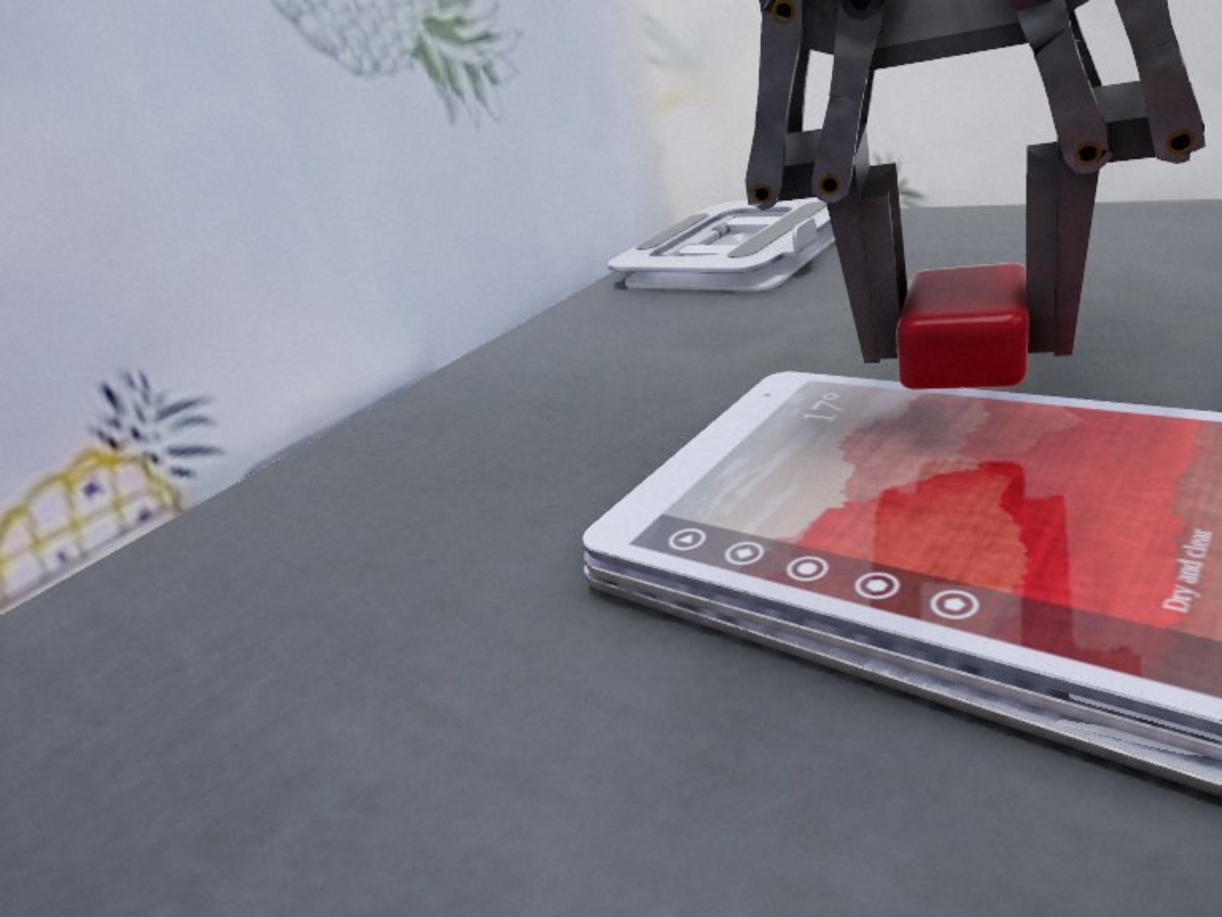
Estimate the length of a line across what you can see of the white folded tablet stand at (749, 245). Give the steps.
Actual span ≈ 13.1 cm
Endpoints: (626, 251), (832, 242)
Span in pixels = √((832 − 626)² + (251 − 242)²) = 206 px
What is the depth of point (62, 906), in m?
0.22
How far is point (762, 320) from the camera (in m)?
0.48
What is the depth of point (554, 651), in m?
0.27
